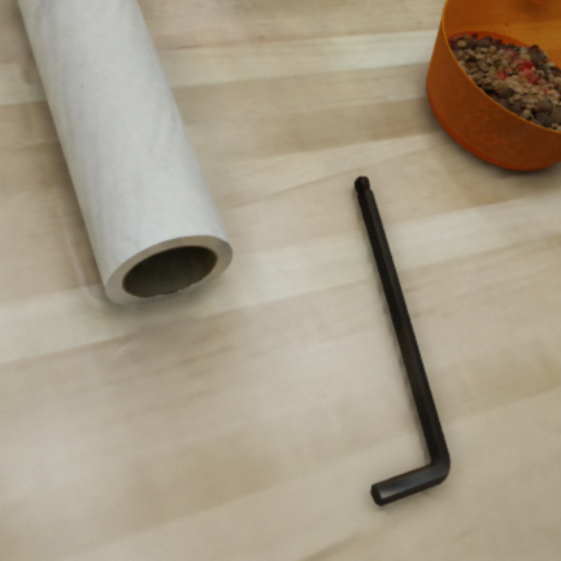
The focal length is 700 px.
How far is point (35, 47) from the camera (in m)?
0.322
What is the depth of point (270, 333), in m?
0.315
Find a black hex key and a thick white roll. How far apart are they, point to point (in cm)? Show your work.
Black hex key: pixel (430, 422), depth: about 30.5 cm
Thick white roll: pixel (111, 66), depth: about 29.7 cm
Offset in the image plane: about 20.4 cm
Depth offset = 30.5 - 29.7 = 0.8 cm
Straight-line distance = sqrt(offset in the image plane^2 + depth offset^2) = sqrt(20.4^2 + 0.8^2) = 20.4 cm
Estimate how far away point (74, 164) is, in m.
0.294
